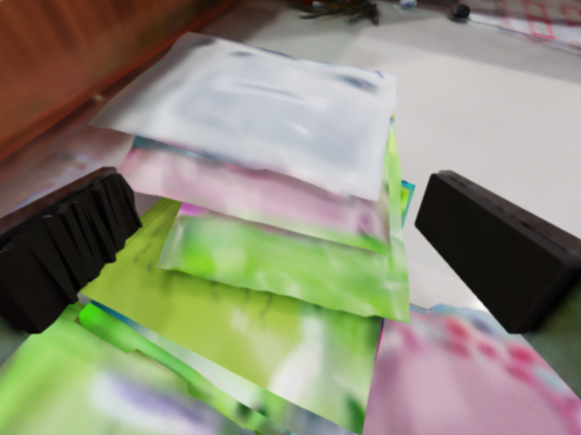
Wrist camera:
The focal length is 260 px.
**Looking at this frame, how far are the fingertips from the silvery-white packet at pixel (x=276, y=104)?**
39 mm

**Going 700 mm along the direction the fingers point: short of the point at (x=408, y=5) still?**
No

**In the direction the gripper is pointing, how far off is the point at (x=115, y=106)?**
40 mm

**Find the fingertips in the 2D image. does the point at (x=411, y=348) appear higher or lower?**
Lower

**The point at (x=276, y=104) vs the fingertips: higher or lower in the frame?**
Higher

